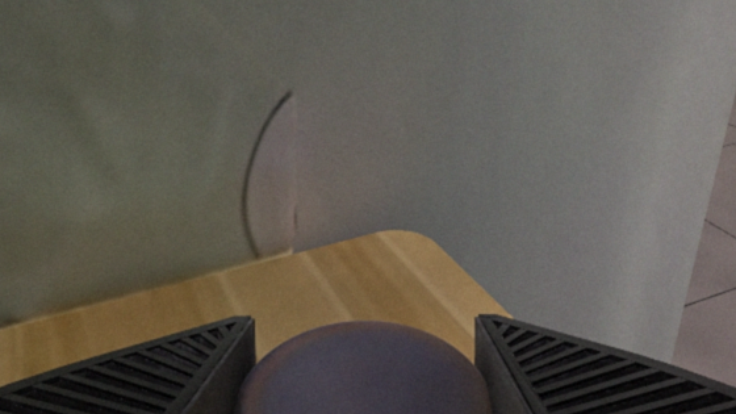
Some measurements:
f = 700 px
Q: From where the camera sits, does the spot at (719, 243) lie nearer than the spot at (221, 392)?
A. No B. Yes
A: A.
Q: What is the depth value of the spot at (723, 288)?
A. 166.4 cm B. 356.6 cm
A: A.
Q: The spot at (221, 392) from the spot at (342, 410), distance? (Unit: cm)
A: 1.5 cm.
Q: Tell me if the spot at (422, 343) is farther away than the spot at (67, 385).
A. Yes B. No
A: A.
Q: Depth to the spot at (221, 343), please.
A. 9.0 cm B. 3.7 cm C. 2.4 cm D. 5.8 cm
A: A.
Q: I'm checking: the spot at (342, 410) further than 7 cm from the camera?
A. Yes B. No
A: A.
